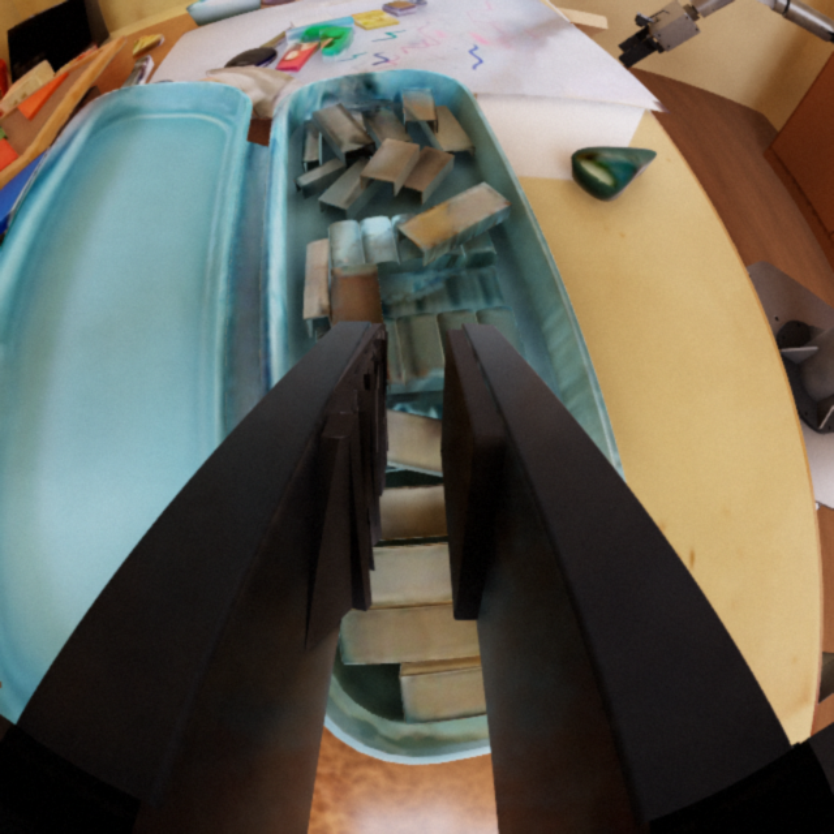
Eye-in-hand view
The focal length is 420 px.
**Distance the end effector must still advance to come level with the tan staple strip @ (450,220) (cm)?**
4.0 centimetres

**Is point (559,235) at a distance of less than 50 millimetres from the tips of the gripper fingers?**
no

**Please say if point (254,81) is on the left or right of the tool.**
left

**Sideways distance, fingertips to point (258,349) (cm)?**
left 3.7 centimetres

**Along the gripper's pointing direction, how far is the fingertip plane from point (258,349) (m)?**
0.012 metres

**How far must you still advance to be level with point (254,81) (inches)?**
4.3 inches

